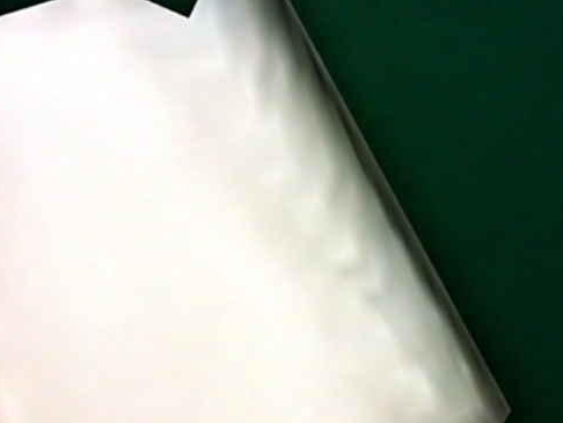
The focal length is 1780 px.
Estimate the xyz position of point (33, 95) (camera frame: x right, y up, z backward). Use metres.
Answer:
(-0.061, 0.028, -0.438)

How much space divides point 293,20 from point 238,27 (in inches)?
0.54

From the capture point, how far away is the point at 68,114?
436 mm

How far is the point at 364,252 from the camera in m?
0.42

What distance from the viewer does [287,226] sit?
42.7 centimetres

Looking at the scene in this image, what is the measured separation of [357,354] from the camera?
0.42m

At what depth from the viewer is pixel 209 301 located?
1.392 ft

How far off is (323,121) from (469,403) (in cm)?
7.7

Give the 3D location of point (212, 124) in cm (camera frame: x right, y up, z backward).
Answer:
(-1.7, 2.1, -43.3)

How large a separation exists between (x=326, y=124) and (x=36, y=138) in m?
0.07

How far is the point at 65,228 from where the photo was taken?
0.43m

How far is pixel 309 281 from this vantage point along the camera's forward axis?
0.42 meters

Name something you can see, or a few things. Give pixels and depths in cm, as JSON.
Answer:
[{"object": "white notched block", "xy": [247, 247], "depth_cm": 42.6}]

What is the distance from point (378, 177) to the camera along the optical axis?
1.403 feet

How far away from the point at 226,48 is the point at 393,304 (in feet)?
0.25
